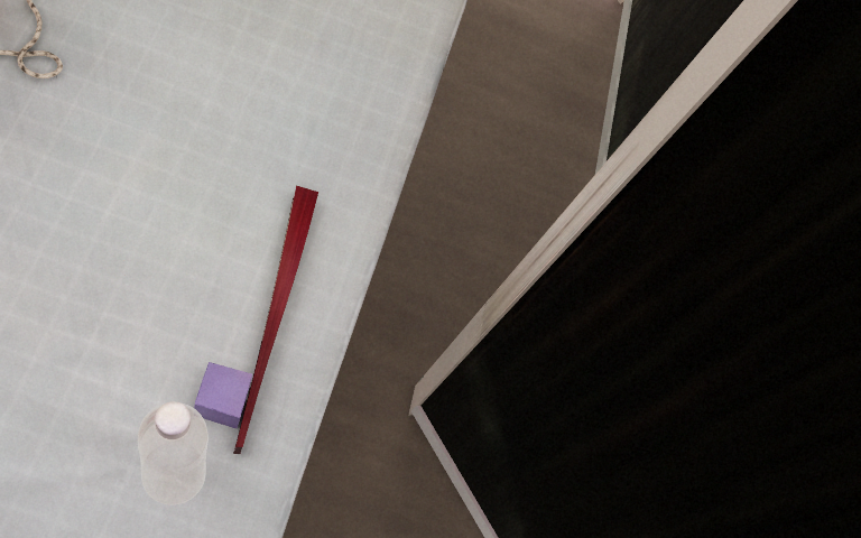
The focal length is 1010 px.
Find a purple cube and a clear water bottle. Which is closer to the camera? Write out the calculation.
Purple cube: pixel (212, 405), depth ~ 109.6 cm
Clear water bottle: pixel (184, 472), depth ~ 96.5 cm
Depths: 96.5 < 109.6
Answer: clear water bottle
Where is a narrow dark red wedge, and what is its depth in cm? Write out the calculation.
Pixel: (286, 274)
Edges: (237, 453), (307, 188)
Span in pixels = sqrt((307 - 237)**2 + (453 - 188)**2) = 274 px
Physical span ~ 33.5 cm
Distance from the camera = focal length * physical span / span in pixels = 1010 * 33.5 / 274 = 123.5 cm
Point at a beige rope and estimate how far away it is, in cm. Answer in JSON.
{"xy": [56, 58], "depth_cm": 125.4}
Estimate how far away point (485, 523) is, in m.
1.855
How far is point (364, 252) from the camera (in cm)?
126.5
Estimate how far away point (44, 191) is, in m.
1.192
